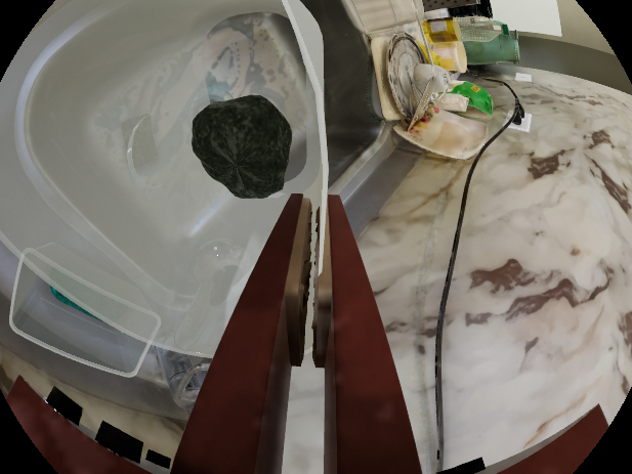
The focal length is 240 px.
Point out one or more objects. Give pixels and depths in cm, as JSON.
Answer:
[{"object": "yellow container", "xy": [430, 28], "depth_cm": 44.4}, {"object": "black power cord", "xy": [518, 120], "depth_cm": 41.2}, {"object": "white floral dish", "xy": [444, 132], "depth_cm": 50.4}]

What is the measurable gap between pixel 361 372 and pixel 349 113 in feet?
2.087

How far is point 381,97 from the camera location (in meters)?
0.443

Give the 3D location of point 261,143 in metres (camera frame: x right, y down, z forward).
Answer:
(-0.027, -0.046, 0.112)

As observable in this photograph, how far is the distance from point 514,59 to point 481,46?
0.397 ft

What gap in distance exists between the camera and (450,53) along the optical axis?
1.626ft

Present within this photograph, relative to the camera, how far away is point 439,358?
0.216 metres

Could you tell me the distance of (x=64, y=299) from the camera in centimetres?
17.0

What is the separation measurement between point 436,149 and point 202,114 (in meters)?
0.518

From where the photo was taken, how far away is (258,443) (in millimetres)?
15

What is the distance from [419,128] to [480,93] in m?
0.211

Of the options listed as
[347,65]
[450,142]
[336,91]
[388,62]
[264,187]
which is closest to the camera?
[264,187]

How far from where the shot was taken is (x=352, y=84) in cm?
48.8

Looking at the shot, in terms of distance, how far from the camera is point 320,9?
13.77 inches

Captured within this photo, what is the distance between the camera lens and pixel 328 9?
1.121ft

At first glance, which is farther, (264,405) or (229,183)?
(229,183)

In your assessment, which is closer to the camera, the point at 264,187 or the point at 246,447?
the point at 246,447

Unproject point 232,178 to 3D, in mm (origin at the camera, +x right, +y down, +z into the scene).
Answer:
(-48, -33, 130)
